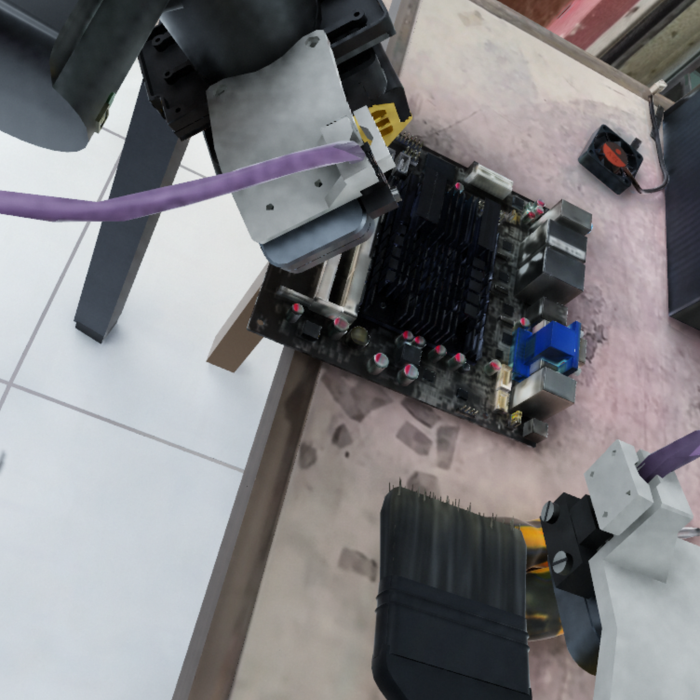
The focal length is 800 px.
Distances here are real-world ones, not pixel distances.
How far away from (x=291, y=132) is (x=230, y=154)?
0.96 inches

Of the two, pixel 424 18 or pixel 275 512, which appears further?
pixel 424 18

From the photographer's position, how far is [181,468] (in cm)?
101.3

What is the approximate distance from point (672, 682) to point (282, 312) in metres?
0.262

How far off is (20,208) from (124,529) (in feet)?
2.604

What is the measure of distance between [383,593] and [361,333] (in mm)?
153

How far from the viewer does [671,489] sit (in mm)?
203

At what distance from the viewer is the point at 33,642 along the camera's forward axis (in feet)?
2.842

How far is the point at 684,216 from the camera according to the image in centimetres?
55.1

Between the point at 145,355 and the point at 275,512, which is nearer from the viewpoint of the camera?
the point at 275,512

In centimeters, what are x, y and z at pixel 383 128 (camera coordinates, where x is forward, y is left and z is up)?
(38.0, -1.6, 10.6)

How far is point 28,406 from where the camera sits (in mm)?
952

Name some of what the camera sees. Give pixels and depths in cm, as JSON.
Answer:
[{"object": "black handled cleaning brush", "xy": [431, 681], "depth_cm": 28.1}, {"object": "small black cooling fan", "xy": [605, 143], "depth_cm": 56.3}]

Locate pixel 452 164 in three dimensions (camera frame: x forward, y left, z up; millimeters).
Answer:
(503, -65, 118)

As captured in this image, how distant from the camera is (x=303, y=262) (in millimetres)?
304

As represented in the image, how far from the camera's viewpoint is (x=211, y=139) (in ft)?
1.120

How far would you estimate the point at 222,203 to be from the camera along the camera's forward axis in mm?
1195

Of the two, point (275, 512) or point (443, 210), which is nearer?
point (275, 512)
